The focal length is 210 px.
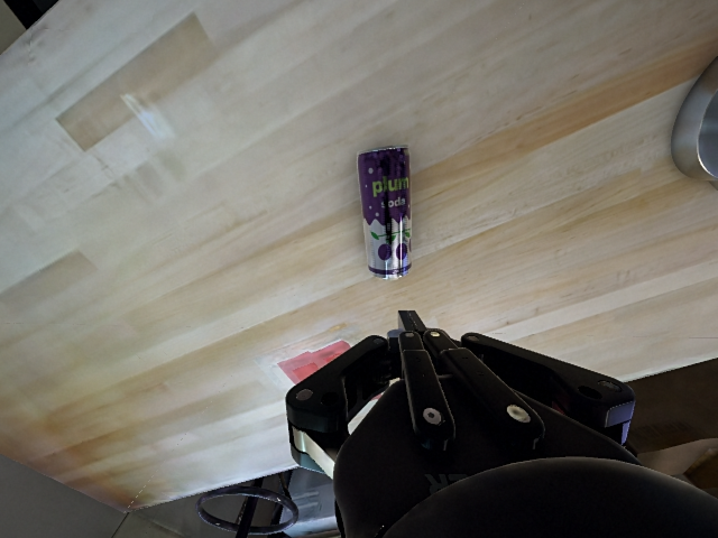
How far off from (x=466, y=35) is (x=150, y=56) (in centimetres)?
29.4

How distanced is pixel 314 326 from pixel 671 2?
49.3cm

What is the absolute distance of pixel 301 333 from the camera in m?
0.34

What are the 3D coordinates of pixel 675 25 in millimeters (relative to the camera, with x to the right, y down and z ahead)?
(285, -220, 191)

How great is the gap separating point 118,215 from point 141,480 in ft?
2.28

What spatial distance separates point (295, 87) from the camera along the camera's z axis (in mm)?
210

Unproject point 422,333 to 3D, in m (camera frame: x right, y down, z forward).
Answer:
(0.038, 0.039, 0.128)

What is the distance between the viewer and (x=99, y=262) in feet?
0.94

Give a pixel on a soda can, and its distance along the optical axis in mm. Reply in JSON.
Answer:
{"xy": [390, 175], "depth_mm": 194}

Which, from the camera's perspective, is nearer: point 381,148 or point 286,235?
point 381,148

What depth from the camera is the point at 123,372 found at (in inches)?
14.69

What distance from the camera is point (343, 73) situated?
20.5 cm

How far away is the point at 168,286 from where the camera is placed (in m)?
0.30

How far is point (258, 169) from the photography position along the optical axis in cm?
24.0

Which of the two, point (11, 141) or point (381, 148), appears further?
point (11, 141)

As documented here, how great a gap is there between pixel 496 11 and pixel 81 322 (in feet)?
2.12

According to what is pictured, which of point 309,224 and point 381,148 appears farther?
point 309,224

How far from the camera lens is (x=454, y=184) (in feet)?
0.81
